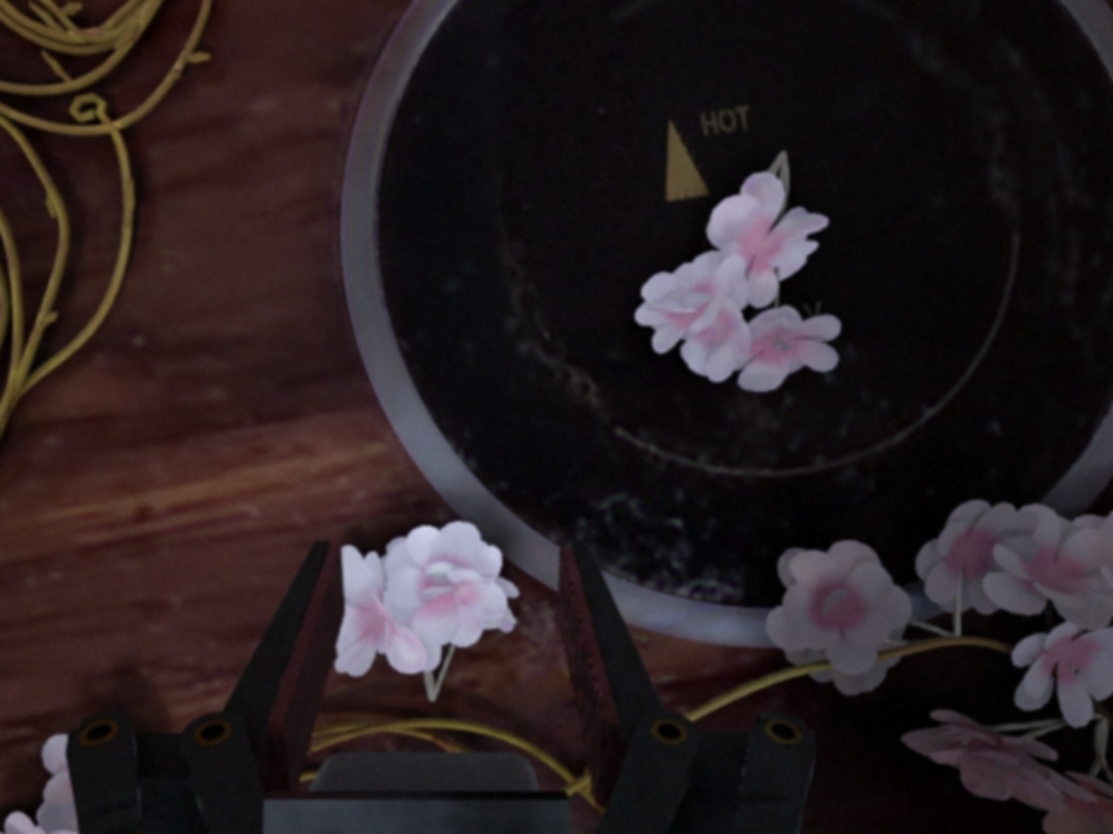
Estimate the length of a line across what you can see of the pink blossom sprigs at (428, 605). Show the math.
Actual size: about 5.6 cm
Opposite edges: (424, 679), (433, 527)
Size in pixels = sqrt((433 - 424)^2 + (679 - 527)^2) = 152 px
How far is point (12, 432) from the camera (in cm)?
28.8
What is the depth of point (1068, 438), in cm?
27.9
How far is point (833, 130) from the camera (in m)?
0.289
